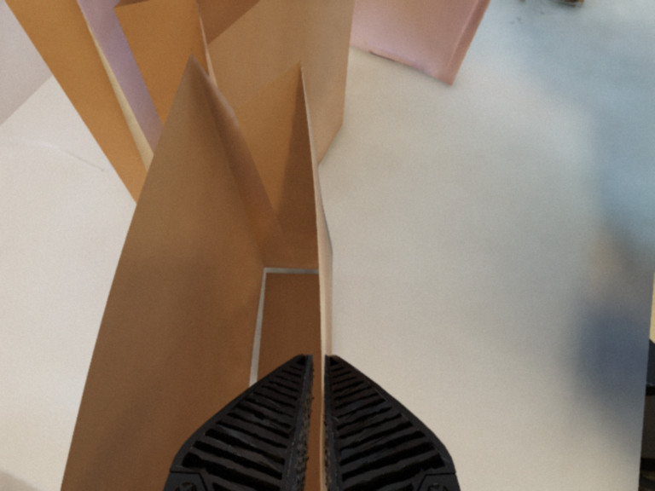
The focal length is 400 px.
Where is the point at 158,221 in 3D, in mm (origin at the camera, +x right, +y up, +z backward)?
(-58, 8, -138)

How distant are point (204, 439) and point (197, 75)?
13.6 centimetres

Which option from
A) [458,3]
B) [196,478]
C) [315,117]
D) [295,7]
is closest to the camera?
[196,478]

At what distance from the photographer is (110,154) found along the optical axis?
34.9cm

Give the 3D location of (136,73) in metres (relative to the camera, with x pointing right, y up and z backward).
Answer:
(-0.123, 0.110, -0.257)

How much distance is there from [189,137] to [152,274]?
0.058 m

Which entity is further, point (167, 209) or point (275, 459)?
point (167, 209)

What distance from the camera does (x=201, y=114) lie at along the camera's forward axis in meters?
0.171

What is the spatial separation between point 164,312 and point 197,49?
0.542 feet

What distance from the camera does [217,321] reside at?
0.738ft

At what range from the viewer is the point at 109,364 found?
0.360 feet

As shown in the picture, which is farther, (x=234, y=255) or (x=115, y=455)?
(x=234, y=255)

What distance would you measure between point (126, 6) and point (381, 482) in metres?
0.233

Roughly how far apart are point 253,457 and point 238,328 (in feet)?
0.677

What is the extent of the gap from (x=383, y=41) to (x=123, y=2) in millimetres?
419

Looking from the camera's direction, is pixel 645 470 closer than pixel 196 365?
No

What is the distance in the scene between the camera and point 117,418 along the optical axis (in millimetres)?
114

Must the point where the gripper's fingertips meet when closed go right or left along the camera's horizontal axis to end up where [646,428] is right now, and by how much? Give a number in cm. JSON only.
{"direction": "right", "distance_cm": 54.3}

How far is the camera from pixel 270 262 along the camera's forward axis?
1.245ft

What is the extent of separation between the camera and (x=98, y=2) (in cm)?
21.2

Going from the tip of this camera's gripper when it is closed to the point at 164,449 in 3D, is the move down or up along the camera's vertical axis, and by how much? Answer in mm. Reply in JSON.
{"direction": "down", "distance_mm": 37}

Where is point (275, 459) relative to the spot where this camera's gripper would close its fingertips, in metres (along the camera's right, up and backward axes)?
(-0.008, -0.008, 0.045)

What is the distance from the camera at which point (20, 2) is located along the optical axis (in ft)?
0.749

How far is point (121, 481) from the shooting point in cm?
11.6

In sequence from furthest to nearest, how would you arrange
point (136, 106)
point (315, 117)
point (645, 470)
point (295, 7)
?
point (645, 470)
point (315, 117)
point (136, 106)
point (295, 7)

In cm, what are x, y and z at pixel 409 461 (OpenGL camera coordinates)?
(1.8, -4.7, -8.6)

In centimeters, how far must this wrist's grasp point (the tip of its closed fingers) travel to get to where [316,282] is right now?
26.5
